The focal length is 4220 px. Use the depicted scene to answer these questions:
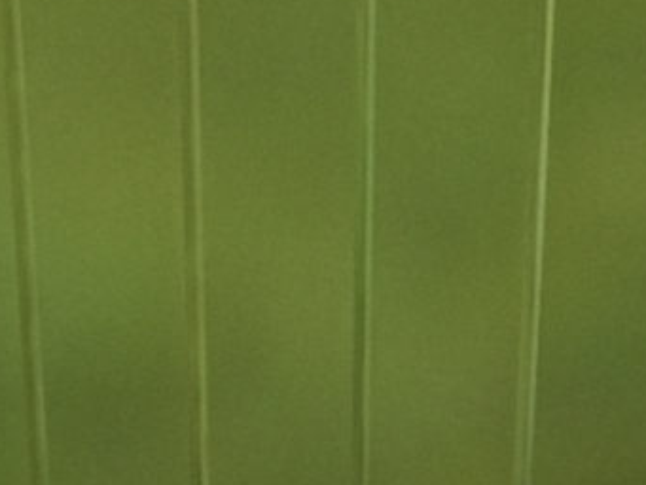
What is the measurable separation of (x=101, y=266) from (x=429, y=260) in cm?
16.3

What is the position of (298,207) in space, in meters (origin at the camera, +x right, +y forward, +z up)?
(-0.012, 2.060, 0.017)

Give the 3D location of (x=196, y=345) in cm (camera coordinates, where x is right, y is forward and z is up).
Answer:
(-6.3, 210.8, -5.2)

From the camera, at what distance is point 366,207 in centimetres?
206.2

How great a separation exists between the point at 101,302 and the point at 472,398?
0.678 feet

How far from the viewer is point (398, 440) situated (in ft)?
7.129

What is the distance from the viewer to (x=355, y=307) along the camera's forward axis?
2108mm

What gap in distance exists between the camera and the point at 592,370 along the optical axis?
7.076 ft

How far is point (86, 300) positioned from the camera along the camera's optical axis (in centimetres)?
208.3

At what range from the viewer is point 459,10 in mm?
1991

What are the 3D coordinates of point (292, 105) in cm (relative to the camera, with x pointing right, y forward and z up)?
(-1.4, 201.7, 6.5)

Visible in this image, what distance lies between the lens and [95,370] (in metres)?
2.115

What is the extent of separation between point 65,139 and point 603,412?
0.342 meters

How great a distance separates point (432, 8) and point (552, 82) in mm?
77

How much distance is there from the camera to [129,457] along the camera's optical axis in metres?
2.158

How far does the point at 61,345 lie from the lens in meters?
2.101

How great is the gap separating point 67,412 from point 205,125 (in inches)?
7.67
